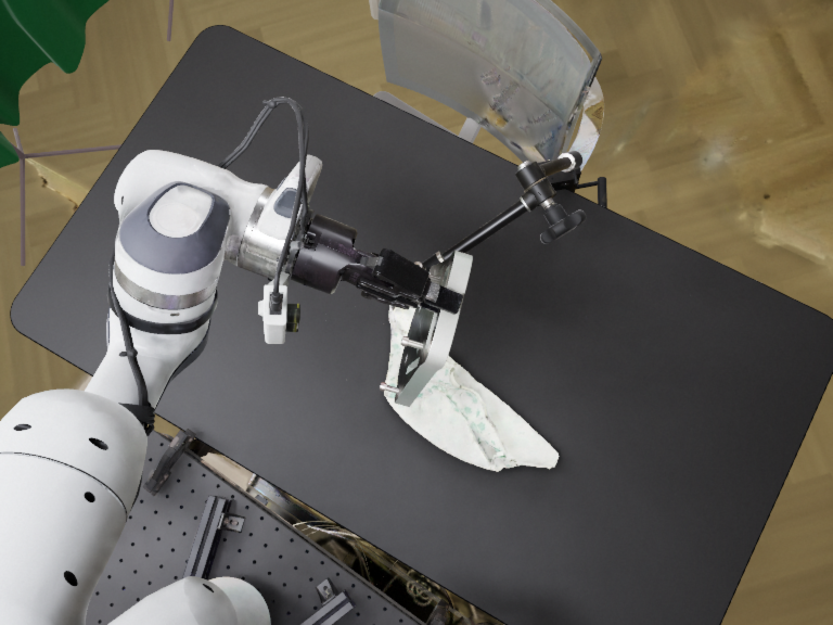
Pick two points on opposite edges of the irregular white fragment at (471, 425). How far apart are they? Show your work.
Actual size ≈ 12.2 cm
Edges: (448, 453), (496, 396)
Apparent size = √((496 − 448)² + (453 − 396)²) = 75 px
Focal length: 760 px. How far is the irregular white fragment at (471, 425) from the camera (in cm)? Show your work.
Distance = focal length × actual size / apparent size = 760 × 12.2 / 75 = 123.6 cm
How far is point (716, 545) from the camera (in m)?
1.175
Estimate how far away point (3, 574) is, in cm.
44.4
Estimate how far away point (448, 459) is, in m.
1.231
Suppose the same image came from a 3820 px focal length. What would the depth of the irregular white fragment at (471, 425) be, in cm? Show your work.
Distance = focal length × actual size / apparent size = 3820 × 12.2 / 75 = 621.4 cm
